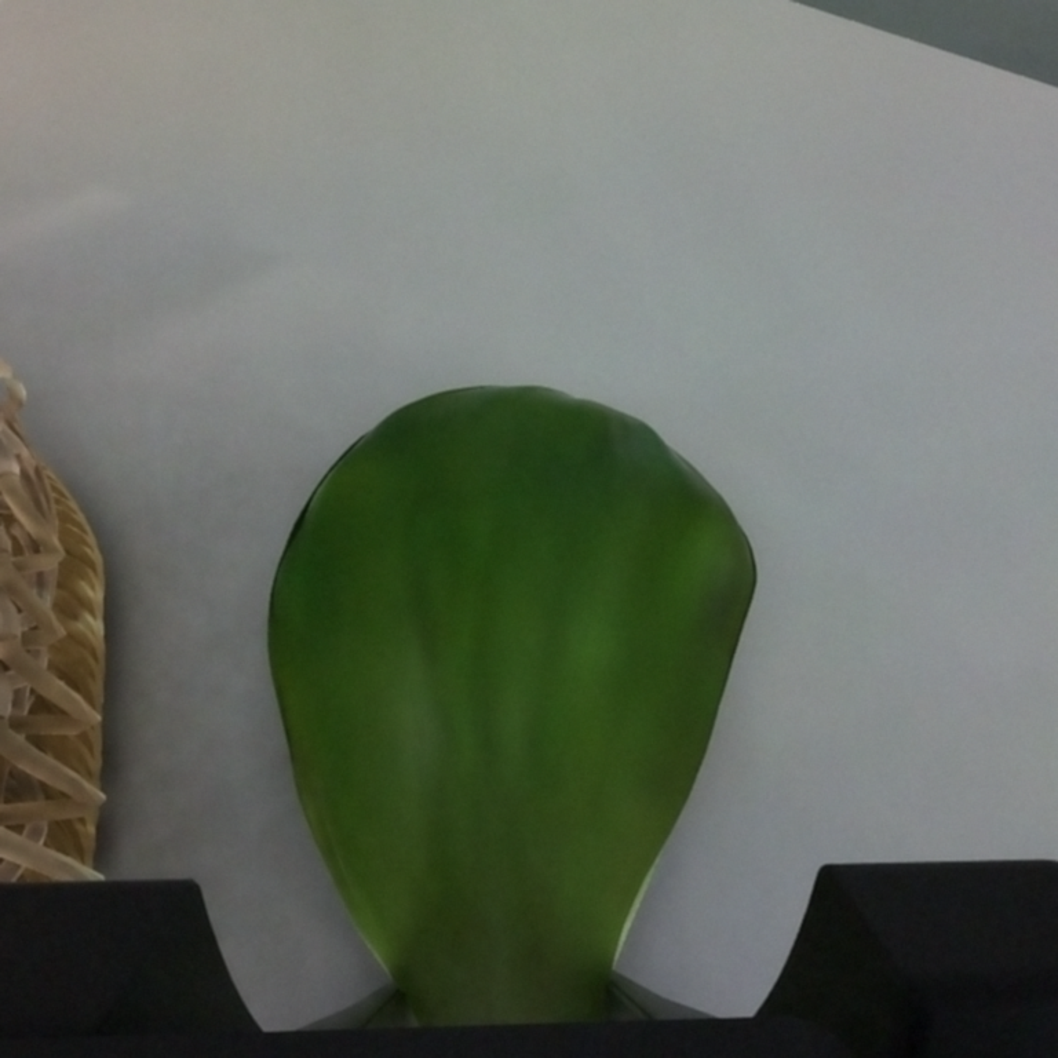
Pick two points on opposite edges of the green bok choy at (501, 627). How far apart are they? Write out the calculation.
Actual span ≈ 12.0 cm
Endpoints: (394, 982), (571, 396)
Span in pixels = √((571 − 394)² + (982 − 396)²) = 612 px
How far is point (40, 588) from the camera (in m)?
0.159
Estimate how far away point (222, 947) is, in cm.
15.2
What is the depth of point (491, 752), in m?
0.119
